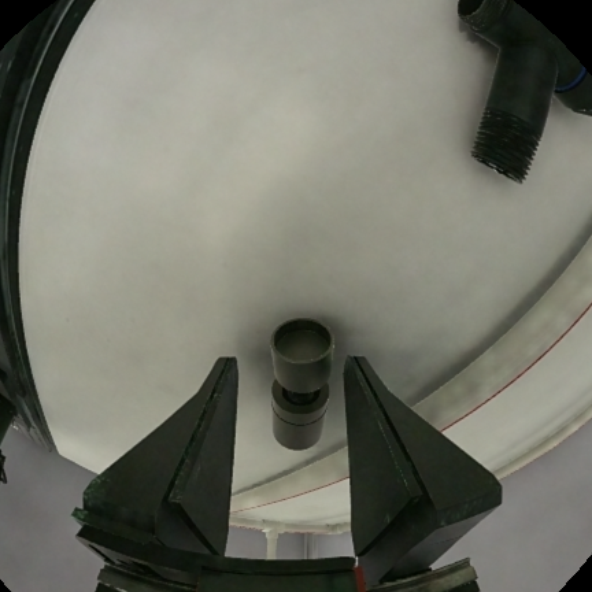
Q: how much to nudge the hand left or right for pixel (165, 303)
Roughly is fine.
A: 2in left
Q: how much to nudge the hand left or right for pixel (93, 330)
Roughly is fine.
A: 4in left
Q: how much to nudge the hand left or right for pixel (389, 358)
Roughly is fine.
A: 2in right
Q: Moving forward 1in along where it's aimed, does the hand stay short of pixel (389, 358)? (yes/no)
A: No
